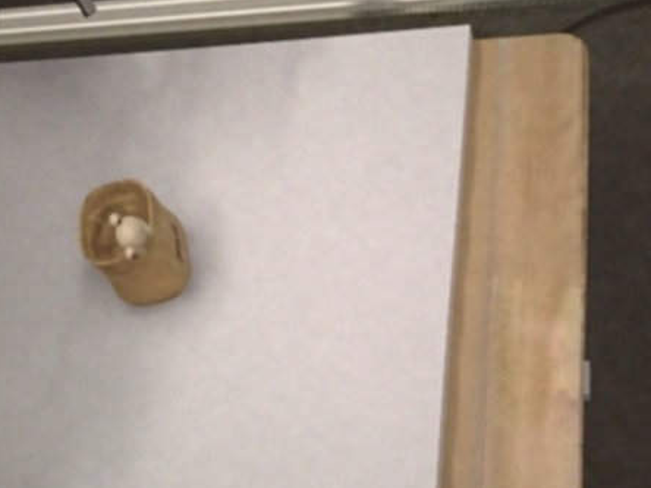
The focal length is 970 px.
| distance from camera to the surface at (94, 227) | 31.2 inches |
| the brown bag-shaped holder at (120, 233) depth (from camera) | 28.6 inches |
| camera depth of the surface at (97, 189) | 30.8 inches |
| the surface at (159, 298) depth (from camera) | 31.3 inches |
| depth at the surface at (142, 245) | 29.3 inches |
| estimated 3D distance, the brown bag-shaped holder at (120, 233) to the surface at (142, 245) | 0.9 inches |
